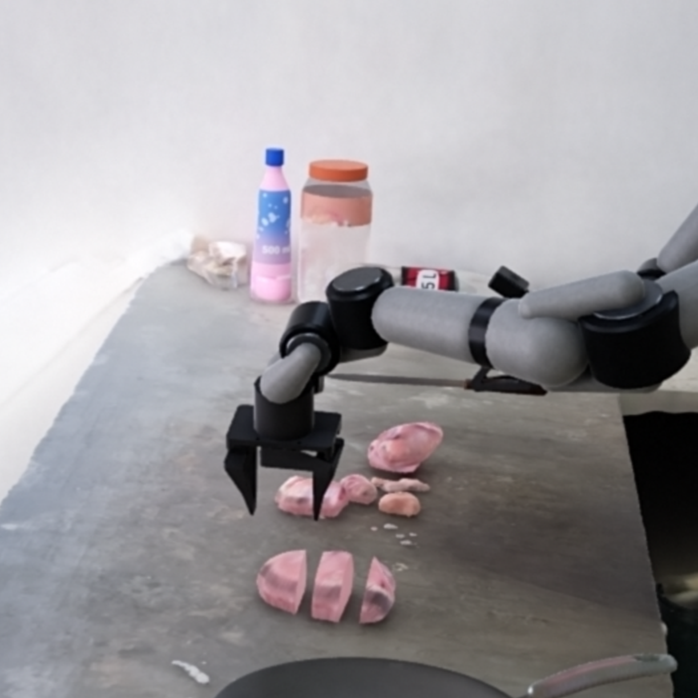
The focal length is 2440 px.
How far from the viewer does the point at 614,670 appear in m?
2.102

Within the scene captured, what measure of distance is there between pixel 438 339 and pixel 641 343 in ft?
0.665

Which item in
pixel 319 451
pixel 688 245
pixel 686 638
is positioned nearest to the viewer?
pixel 319 451

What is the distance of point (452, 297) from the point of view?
2165 millimetres

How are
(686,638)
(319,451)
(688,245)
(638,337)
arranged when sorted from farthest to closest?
(686,638), (688,245), (319,451), (638,337)

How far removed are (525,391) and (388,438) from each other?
21.7 centimetres

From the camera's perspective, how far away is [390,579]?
240.3 centimetres

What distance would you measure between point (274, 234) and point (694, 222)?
91.3 centimetres

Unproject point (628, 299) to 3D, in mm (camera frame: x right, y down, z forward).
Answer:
(235, -41, 2053)

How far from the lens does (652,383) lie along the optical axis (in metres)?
2.063

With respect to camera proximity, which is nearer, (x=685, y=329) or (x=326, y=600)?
(x=685, y=329)

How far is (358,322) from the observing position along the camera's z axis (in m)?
2.227

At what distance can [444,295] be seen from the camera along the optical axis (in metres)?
2.172

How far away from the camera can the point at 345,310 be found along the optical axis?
2225mm

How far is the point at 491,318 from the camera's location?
6.949ft

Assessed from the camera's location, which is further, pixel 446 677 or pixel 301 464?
pixel 301 464

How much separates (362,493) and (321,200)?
36.37 inches

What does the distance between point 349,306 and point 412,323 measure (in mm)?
73

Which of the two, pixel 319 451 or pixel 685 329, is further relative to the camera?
pixel 319 451

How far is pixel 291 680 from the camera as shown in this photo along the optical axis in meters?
2.104

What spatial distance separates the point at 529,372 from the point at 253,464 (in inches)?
15.31

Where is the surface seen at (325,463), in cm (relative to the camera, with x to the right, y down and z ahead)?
(-2.3, 10.8, 230.7)

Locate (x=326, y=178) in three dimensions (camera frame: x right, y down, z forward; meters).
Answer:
(-0.033, -0.247, 3.544)
